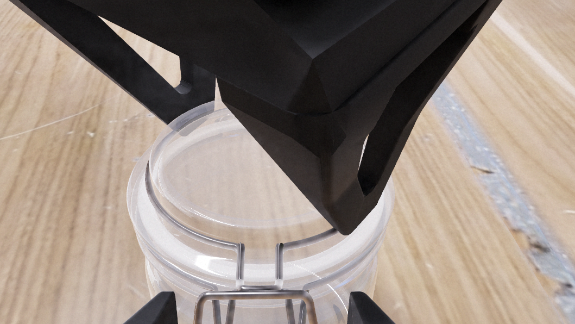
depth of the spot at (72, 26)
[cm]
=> 13.4
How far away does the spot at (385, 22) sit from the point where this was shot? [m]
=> 0.068
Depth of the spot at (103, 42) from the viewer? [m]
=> 0.142
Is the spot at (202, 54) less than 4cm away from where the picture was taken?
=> No.
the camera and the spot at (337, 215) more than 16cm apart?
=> No.
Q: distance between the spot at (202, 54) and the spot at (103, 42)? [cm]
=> 7.6
